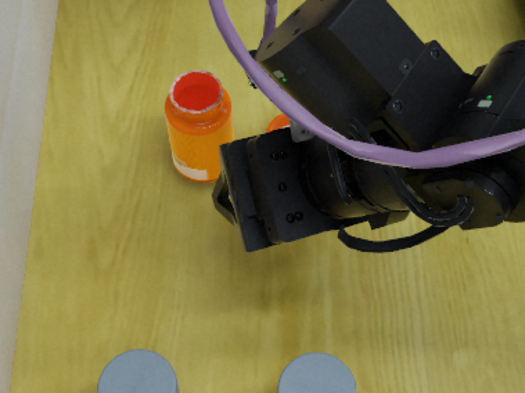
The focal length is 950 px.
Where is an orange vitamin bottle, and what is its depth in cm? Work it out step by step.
Pixel: (190, 121)
Opposite edges: (167, 128), (232, 123)
Span in pixels = sqrt((232 - 167)^2 + (128 - 123)^2) = 65 px
Actual span ≈ 5.0 cm
Depth = focal length * actual span / span in pixels = 950 * 5.0 / 65 = 73.1 cm
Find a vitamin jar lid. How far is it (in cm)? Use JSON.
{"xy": [144, 379], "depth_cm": 60.1}
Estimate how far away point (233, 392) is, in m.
0.698
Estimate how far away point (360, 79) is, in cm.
45.6
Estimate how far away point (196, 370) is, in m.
0.706
